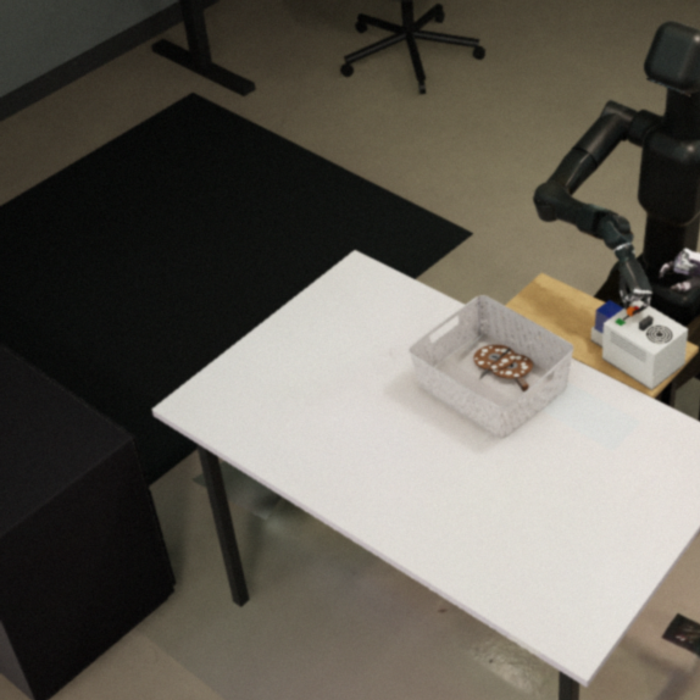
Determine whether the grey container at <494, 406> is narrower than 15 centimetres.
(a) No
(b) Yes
a
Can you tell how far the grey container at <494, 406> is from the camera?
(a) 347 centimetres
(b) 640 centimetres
a
